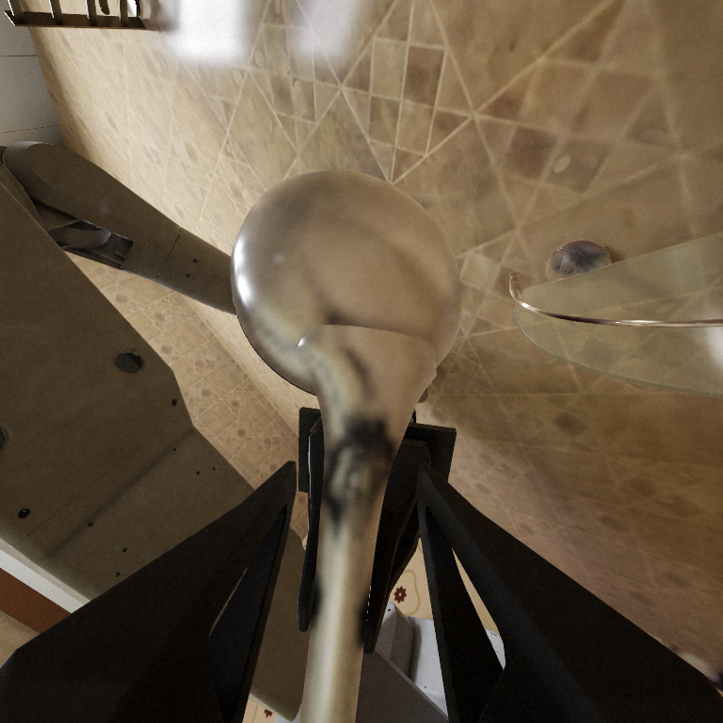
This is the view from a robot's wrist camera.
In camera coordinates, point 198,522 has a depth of 37 centimetres.
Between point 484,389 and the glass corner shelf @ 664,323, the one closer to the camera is the glass corner shelf @ 664,323.
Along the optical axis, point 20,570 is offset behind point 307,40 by 68 centimetres.
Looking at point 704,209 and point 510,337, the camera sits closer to point 704,209.
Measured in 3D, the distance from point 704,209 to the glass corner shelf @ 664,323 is 24 centimetres.
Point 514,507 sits 82 centimetres from the camera.
